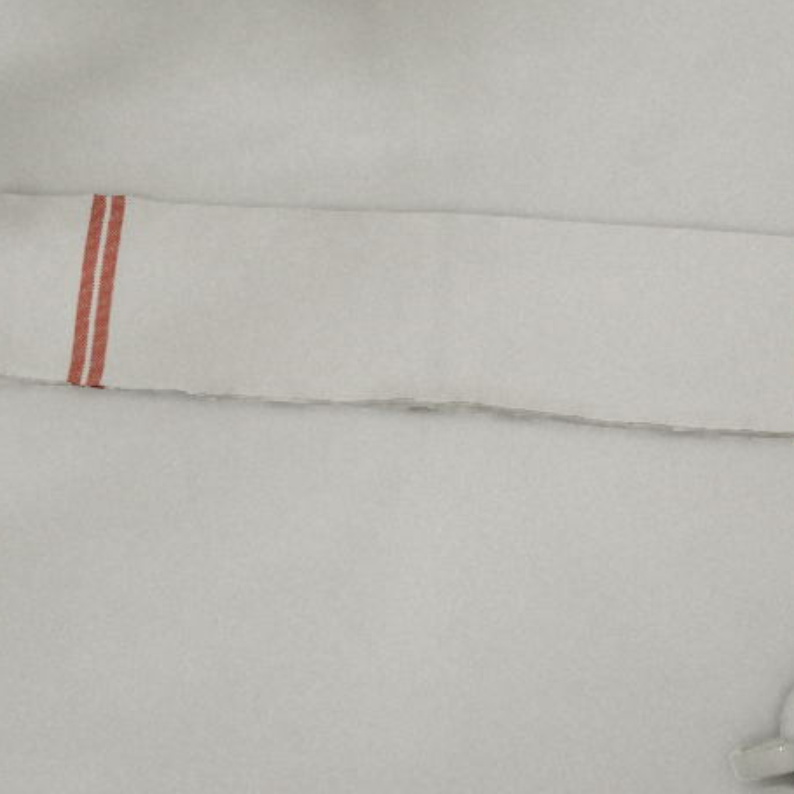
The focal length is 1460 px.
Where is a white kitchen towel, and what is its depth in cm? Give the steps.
Location: (192, 302)
Endpoints: (444, 409), (457, 213)
Apparent span = √((457 - 444)² + (409 - 213)²) = 196 px
Real span ≈ 14.2 cm
Distance = focal length · real span / apparent span = 1460 · 14.2 / 196 = 105.8 cm
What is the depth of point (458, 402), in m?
1.006
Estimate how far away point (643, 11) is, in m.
1.085
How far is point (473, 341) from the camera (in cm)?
101.6
